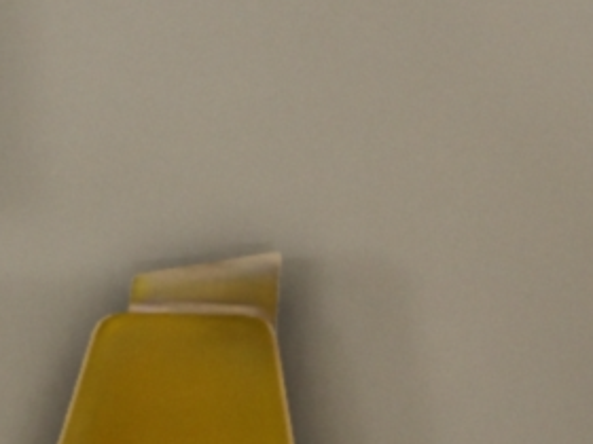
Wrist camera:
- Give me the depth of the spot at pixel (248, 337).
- Approx. 16.5 cm
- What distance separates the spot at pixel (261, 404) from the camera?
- Approx. 16.1 cm
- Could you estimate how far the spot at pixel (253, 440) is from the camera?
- Approx. 15.8 cm
